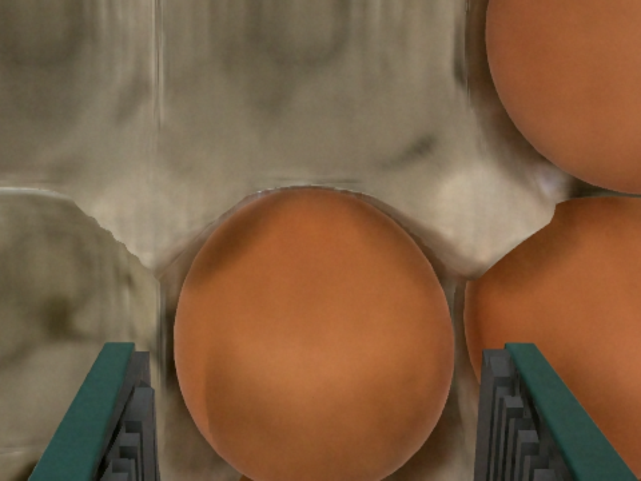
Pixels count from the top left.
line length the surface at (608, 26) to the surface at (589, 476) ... 62 millimeters
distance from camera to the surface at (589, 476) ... 105 millimeters
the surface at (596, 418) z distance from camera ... 153 millimeters
